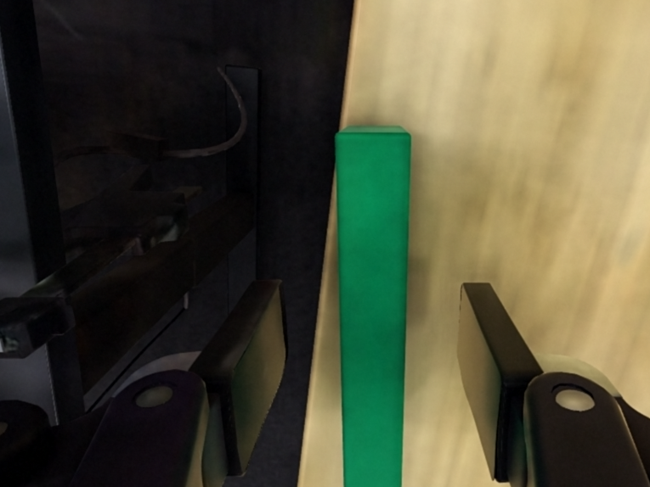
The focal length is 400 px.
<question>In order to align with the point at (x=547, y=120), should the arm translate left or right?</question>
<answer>right</answer>
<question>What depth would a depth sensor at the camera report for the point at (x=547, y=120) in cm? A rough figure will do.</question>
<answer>10</answer>
